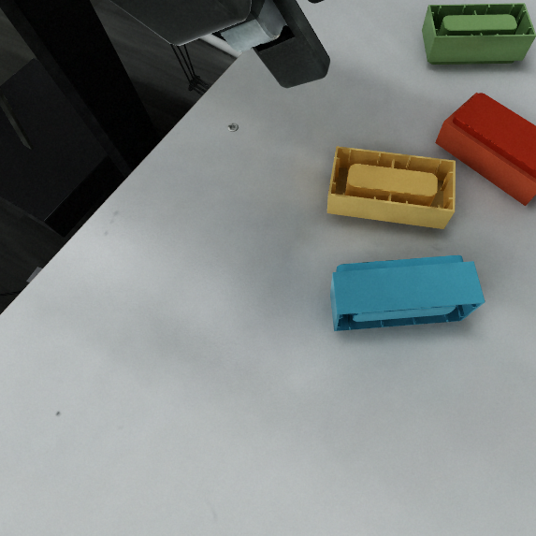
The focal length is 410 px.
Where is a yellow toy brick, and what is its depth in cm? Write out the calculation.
Location: (374, 195)
Endpoints: (330, 180), (455, 195)
Apparent size = √((455 - 330)² + (195 - 180)²) = 126 px
True size ≈ 6.8 cm
Distance = focal length × true size / apparent size = 410 × 6.8 / 126 = 22.1 cm
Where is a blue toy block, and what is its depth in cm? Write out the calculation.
Location: (371, 294)
Endpoints: (330, 298), (480, 286)
Apparent size = √((480 - 330)² + (298 - 286)²) = 150 px
True size ≈ 6.6 cm
Distance = focal length × true size / apparent size = 410 × 6.6 / 150 = 18.0 cm
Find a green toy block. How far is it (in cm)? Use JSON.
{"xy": [463, 40], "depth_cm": 26.2}
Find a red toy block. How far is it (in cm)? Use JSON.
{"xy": [478, 139], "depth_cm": 22.9}
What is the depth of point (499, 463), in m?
0.178
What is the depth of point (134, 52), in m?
1.497
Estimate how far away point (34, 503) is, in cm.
17.5
